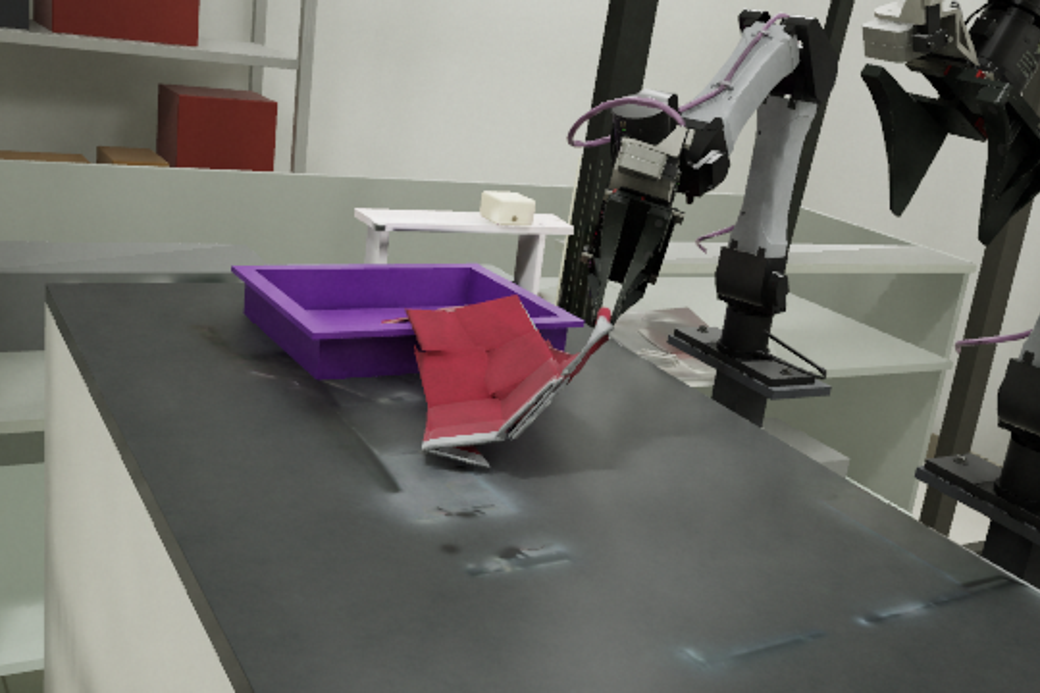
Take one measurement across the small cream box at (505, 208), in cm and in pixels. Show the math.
Physical size: about 8.1 cm
Opposite edges: (481, 207), (535, 210)
Size in pixels = sqrt((535 - 481)^2 + (210 - 207)^2) = 54 px
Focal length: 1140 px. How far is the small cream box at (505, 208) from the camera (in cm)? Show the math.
Depth = focal length * physical size / size in pixels = 1140 * 8.1 / 54 = 171.0 cm
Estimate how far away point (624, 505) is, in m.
1.054
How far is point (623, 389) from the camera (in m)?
1.375
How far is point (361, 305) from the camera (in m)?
1.532
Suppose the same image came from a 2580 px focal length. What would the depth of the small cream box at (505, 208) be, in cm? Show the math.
Depth = focal length * physical size / size in pixels = 2580 * 8.1 / 54 = 387.0 cm
